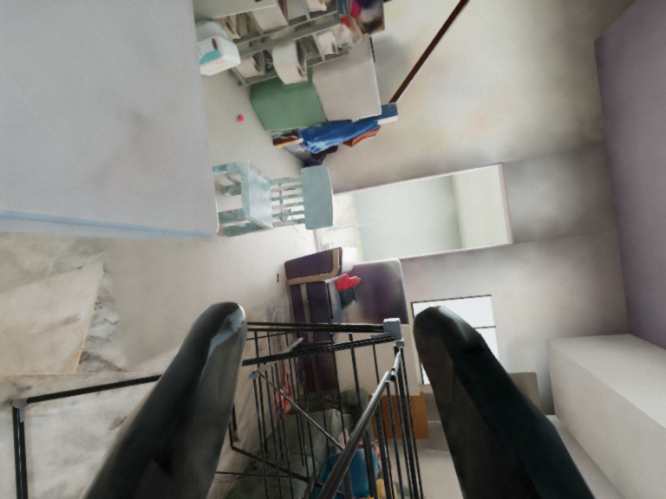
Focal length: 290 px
gripper-frame offset to the black drying rack near (x=332, y=480)? Roughly is fine.
Answer:
right: 0 centimeters, down: 33 centimeters and forward: 7 centimeters
Determine if the end effector, advanced 16 centimeters along its pointing direction, would still be short of the point at (x=55, y=3).
Answer:
yep
In the wrist view, how should the gripper be shifted to sit in line with the point at (x=36, y=139)? Roughly is fine.
Answer:
left: 21 centimeters and up: 4 centimeters
Please state the horizontal and vertical adjustment that aligns the gripper's axis with the point at (x=55, y=3). Roughly is fine.
Answer:
left: 23 centimeters and up: 13 centimeters
By how much should the gripper move forward to bring its tips level with the point at (x=103, y=0)? Roughly is fine.
Answer:
about 29 centimeters
Relative to the gripper's current aim, how far over and up or down is the point at (x=103, y=0)? Roughly is fine.
Answer:
left: 22 centimeters and up: 14 centimeters
